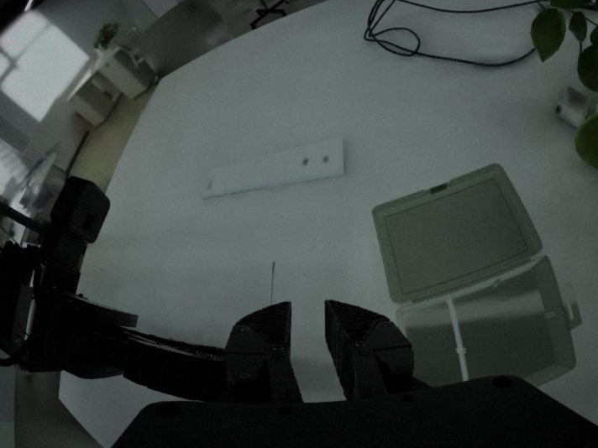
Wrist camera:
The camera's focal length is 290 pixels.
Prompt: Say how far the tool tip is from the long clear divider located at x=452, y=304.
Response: about 14.3 cm

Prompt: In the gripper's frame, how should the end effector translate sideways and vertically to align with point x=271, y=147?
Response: left by 4.1 cm and up by 18.4 cm

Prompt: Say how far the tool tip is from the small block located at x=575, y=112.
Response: about 41.1 cm

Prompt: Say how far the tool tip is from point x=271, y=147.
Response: about 36.4 cm

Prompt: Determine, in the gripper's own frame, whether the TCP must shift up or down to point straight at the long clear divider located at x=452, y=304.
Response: down

